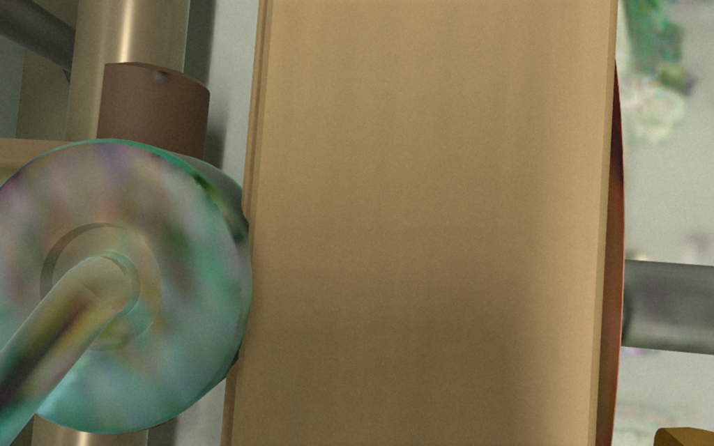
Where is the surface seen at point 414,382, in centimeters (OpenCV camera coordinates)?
(0.9, 2.4, 9.2)

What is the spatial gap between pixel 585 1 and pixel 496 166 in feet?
0.094

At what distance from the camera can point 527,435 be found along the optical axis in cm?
8.9

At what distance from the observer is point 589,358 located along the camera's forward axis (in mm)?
89

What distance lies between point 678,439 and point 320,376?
51 millimetres

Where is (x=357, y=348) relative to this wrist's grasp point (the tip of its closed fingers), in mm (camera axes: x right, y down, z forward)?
(-6, -17, 1)

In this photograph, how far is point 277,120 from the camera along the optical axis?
0.320 ft

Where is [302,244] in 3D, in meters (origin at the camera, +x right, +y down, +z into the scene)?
(-0.009, 0.003, 0.096)

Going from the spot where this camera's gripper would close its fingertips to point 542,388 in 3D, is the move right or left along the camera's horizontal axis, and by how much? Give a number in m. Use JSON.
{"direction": "right", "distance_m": 0.021}

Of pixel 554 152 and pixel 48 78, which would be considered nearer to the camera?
pixel 554 152

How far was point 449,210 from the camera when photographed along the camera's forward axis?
93 millimetres

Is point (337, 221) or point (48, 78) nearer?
point (337, 221)

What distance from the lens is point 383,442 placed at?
92 millimetres

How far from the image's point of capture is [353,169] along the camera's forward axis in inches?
3.76

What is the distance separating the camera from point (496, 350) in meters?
0.091

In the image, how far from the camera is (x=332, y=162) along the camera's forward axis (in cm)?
9.6

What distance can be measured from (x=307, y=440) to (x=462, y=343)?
2.8 centimetres

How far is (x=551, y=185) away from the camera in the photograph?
91 mm

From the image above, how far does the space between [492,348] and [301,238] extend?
0.034 metres

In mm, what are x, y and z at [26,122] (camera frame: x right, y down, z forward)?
(-219, -67, 399)

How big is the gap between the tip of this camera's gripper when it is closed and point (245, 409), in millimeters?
25

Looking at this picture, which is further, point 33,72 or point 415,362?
point 33,72

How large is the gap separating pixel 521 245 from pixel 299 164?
3.7 centimetres

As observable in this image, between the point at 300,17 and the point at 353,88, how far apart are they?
0.015 metres
